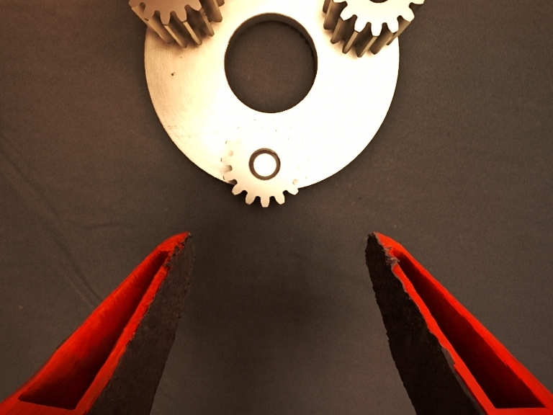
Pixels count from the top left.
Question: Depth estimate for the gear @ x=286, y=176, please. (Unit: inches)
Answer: 5.2

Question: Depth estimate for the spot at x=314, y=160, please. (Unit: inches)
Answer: 6.2

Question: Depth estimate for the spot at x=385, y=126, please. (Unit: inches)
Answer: 6.3

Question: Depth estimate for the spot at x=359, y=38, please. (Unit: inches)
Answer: 5.4

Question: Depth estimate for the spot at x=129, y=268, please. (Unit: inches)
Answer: 6.9

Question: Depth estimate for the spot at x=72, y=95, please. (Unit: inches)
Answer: 6.3

